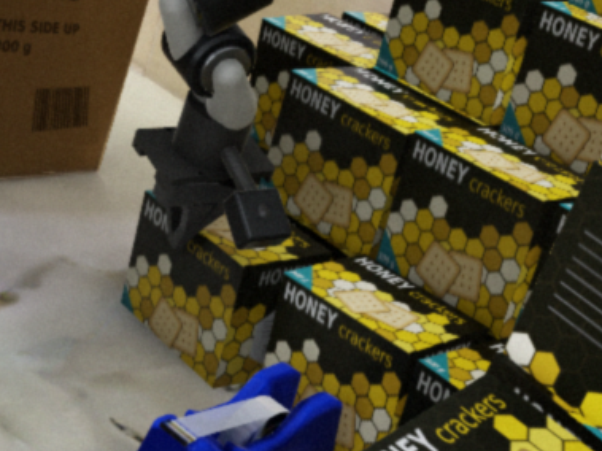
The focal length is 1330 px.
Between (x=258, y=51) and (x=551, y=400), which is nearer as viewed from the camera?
(x=551, y=400)

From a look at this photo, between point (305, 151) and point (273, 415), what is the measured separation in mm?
314

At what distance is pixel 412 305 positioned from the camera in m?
1.082

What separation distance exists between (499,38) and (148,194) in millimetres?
337

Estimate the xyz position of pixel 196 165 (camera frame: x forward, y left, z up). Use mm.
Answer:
(1046, 83, 47)

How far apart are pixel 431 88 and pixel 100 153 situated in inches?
16.29

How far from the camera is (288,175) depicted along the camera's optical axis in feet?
3.998

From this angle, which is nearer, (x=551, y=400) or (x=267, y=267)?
(x=551, y=400)

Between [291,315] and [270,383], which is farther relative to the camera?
[291,315]

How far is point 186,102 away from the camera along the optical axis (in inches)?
40.76

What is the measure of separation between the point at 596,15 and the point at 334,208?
284 mm

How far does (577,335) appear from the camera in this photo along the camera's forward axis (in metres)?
0.712

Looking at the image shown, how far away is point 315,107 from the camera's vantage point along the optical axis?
1186 millimetres

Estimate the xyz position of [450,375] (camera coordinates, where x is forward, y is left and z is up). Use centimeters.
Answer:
(99.5, -11.2, -11.3)

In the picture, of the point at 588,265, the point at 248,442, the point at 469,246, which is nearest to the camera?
the point at 588,265

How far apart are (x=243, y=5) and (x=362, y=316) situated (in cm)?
26.5

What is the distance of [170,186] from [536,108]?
0.339 metres

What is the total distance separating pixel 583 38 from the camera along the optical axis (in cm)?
111.3

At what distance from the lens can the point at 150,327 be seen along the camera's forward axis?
118.0cm

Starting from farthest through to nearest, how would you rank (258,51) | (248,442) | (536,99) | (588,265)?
1. (258,51)
2. (536,99)
3. (248,442)
4. (588,265)

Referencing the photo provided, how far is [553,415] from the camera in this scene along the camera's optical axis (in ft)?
2.360

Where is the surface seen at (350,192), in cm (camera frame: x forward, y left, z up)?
(117.1, -4.3, 2.9)

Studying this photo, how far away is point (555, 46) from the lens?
1.134 m
